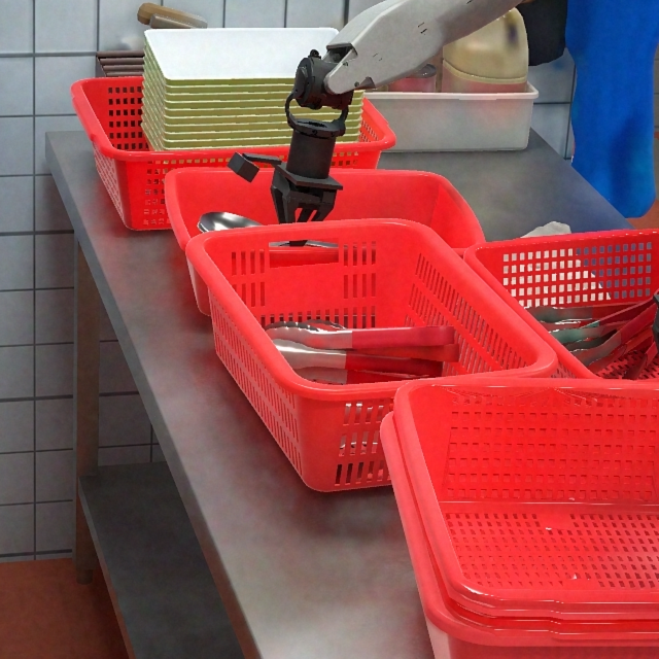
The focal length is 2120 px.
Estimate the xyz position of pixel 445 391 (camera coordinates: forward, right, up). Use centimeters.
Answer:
(212.3, 11.6, -6.2)

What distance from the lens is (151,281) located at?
2845 millimetres

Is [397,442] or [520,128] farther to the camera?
[520,128]

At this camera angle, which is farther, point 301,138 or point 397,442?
point 301,138

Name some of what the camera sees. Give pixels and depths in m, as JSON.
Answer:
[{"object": "nested red basket", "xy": [420, 438], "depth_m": 2.123}, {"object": "yellow-green tray", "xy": [272, 126], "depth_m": 3.053}]

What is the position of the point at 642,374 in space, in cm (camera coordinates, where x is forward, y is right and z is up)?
(265.5, 39.1, -5.6)

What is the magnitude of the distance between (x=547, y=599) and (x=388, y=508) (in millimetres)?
570

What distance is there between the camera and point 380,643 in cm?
206.2

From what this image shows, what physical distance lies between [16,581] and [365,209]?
1.079 meters

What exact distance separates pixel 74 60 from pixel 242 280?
873 mm

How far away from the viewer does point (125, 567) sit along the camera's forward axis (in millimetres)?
3297

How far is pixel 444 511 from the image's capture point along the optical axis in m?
2.138

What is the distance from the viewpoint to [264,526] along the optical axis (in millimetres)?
2257

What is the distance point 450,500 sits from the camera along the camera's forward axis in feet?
7.056

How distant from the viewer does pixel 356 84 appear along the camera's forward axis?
8.890 feet

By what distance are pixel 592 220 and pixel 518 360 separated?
2.648ft

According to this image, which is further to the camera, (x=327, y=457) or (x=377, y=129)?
(x=377, y=129)

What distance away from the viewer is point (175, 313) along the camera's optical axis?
9.032 feet
